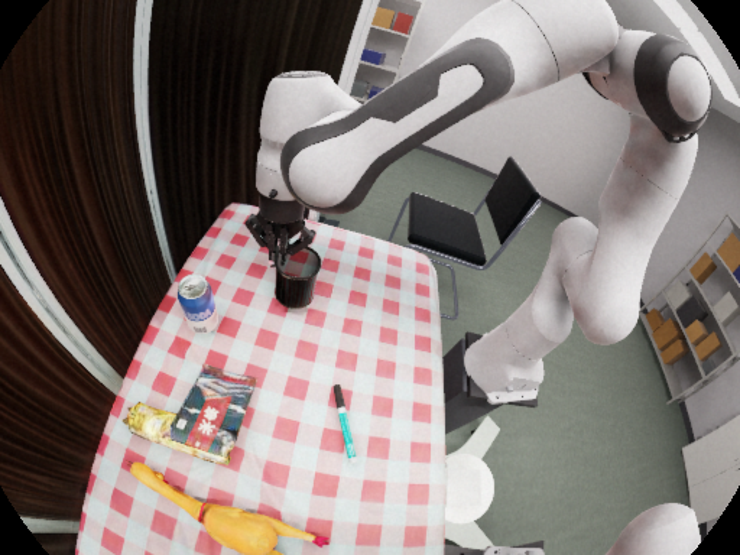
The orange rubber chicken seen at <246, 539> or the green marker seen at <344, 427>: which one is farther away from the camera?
The green marker
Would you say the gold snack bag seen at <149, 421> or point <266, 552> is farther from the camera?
The gold snack bag seen at <149, 421>
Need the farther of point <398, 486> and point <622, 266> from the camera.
Point <398, 486>
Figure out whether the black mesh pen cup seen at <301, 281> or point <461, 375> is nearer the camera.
The black mesh pen cup seen at <301, 281>
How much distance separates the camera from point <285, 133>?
Roughly 32 cm
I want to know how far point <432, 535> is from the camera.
Roughly 36 cm
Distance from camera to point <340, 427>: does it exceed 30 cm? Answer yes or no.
Yes
